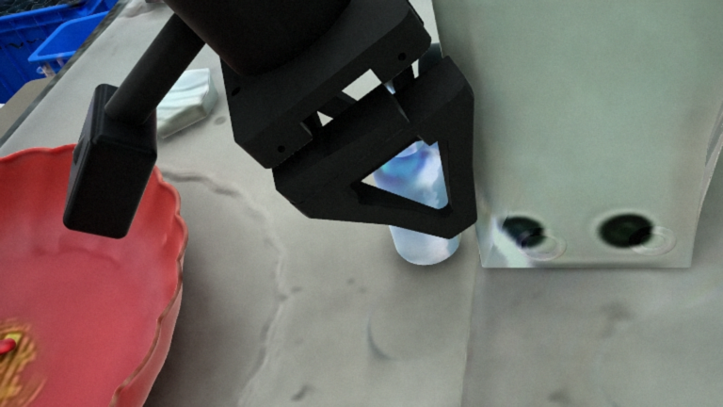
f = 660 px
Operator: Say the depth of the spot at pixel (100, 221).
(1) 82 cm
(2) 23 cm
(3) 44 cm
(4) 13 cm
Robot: 2
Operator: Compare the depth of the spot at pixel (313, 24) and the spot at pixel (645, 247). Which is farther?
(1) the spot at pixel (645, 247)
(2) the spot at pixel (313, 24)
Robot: 1
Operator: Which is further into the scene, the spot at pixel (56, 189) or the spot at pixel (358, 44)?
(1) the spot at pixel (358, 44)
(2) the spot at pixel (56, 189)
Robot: 2
